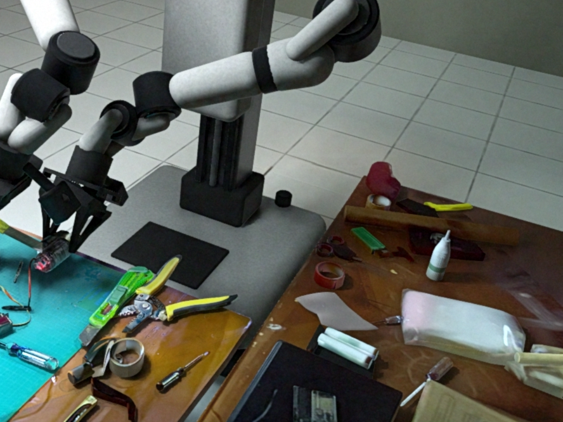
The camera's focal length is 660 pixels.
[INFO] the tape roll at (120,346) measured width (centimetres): 3.9
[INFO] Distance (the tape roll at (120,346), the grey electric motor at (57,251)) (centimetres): 18.9
